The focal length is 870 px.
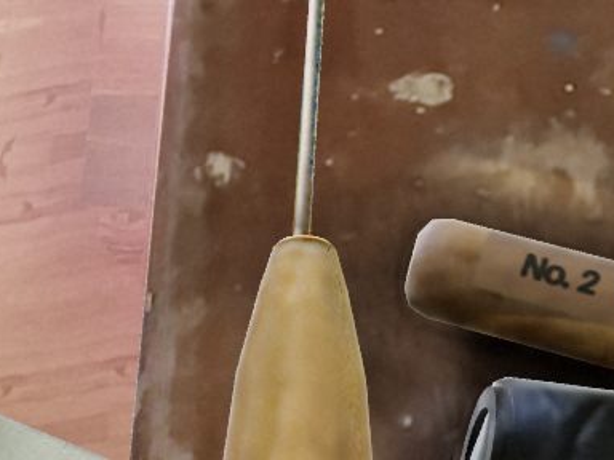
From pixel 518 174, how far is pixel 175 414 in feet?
0.30

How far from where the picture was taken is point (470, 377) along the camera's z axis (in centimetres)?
18.1

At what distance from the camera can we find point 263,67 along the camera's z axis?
20.7cm

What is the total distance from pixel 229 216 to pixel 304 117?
0.07 meters

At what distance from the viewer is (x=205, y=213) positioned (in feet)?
0.64

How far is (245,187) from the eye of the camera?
196mm

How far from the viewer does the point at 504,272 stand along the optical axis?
16.7 centimetres

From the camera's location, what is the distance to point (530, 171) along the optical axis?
198mm

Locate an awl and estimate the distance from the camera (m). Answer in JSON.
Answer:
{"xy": [295, 342], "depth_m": 0.109}

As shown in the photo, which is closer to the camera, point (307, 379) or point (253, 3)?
point (307, 379)

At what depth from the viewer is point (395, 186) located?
0.20 metres

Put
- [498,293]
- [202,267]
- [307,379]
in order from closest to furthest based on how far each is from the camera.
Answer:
[307,379] < [498,293] < [202,267]

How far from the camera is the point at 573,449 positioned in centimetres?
13.9

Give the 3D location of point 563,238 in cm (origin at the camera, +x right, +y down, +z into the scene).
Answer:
(5.6, 0.2, 19.2)

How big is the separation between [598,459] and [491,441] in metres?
0.02

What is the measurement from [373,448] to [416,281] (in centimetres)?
3.5

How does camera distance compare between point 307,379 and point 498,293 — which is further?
point 498,293

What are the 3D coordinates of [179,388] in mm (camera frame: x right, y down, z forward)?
(-26, 33, 180)
